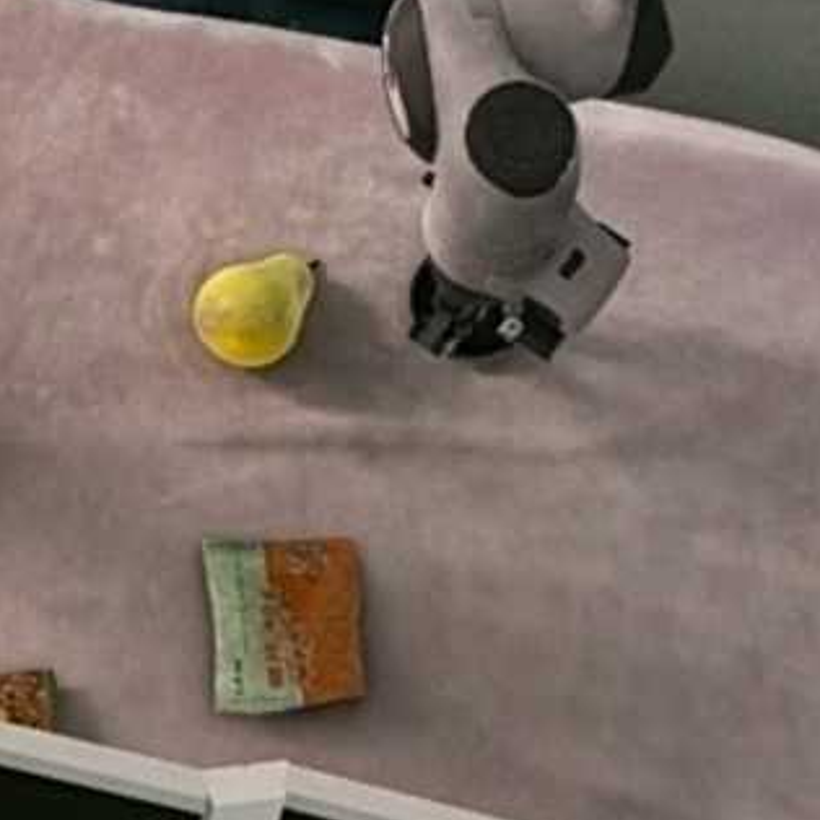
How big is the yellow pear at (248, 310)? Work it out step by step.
Actual span ≈ 7.2 cm
Opposite edges: (231, 363), (266, 259)
Span in pixels = √((266 - 231)² + (363 - 259)²) = 110 px
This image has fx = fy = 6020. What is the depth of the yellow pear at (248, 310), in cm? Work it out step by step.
Distance = focal length · actual span / span in pixels = 6020 · 7.2 / 110 = 394.0 cm
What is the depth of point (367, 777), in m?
3.94
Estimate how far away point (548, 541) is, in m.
3.98
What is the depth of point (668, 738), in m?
3.95
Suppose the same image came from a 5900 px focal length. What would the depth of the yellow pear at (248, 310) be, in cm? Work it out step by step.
Distance = focal length · actual span / span in pixels = 5900 · 7.2 / 110 = 386.2 cm
